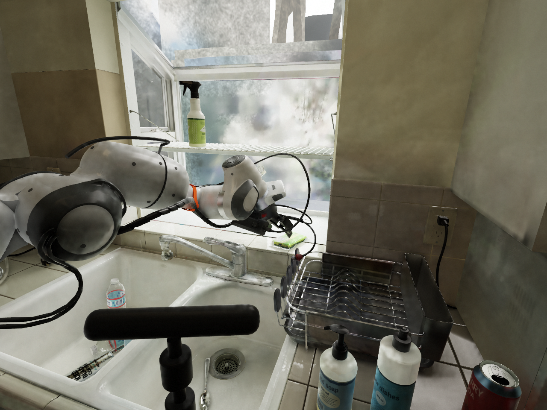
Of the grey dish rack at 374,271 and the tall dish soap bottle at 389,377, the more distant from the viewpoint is the grey dish rack.
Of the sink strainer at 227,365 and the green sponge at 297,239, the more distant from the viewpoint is the green sponge.
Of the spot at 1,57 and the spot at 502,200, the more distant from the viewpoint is the spot at 1,57.
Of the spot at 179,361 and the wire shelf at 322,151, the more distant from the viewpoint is the wire shelf at 322,151.
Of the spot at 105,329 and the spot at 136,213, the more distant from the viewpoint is the spot at 136,213.
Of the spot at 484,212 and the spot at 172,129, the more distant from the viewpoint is the spot at 172,129.
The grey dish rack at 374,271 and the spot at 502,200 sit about 45.0 cm from each other.
